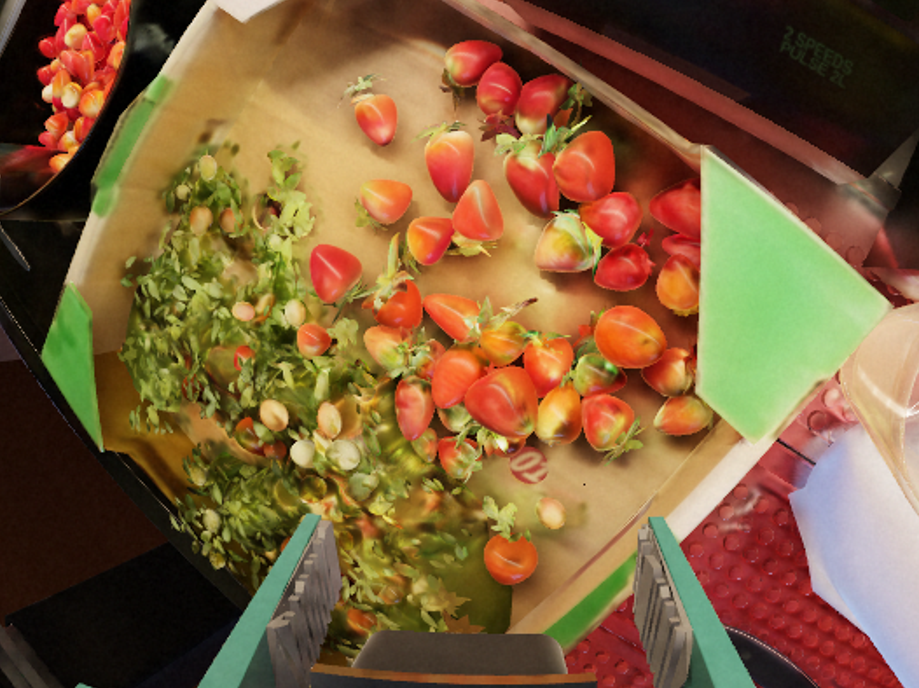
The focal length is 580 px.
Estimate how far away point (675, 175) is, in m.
0.254
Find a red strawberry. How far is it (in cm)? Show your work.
Position in the image: (329, 285)
Endpoints: (312, 251), (350, 289)
Size in pixels = √((350 - 312)² + (289 - 251)²) = 54 px
Real size ≈ 2.7 cm
Distance = focal length × real size / size in pixels = 580 × 2.7 / 54 = 29.0 cm
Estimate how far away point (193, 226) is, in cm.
31.3
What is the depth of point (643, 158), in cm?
25.8
